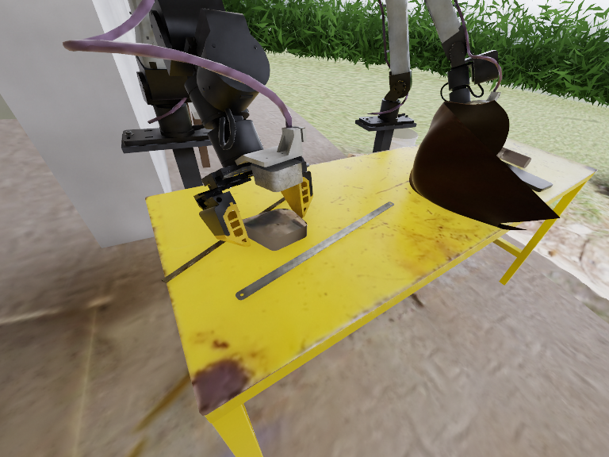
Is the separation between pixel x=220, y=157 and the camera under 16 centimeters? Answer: Nope.
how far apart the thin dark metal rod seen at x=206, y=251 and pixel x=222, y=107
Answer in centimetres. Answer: Approximately 17.1 centimeters.
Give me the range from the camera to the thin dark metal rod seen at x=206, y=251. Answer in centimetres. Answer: Depth: 34.2 centimeters.
